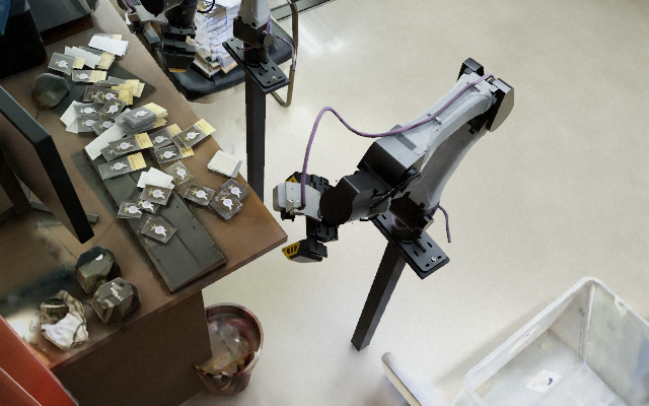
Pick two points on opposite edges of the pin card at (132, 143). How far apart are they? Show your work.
True span ≈ 8.6 cm
Endpoints: (111, 148), (150, 139)
Apparent span = √((150 − 111)² + (148 − 139)²) = 40 px
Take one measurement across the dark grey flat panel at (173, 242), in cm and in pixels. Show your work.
True span ≈ 12.8 cm
Endpoints: (149, 258), (201, 225)
Apparent span = √((201 − 149)² + (258 − 225)²) = 62 px
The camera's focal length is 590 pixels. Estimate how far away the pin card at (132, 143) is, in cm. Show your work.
Depth = focal length × true span / apparent span = 590 × 8.6 / 40 = 126.8 cm
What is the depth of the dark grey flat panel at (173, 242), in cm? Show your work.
Depth = focal length × true span / apparent span = 590 × 12.8 / 62 = 121.8 cm
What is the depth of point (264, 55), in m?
1.51
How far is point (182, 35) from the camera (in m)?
1.15
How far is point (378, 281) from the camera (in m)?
1.49
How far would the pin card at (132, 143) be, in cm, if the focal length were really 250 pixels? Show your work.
Depth = focal length × true span / apparent span = 250 × 8.6 / 40 = 53.8 cm
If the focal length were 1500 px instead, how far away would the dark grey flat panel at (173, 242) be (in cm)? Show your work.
Depth = focal length × true span / apparent span = 1500 × 12.8 / 62 = 309.7 cm
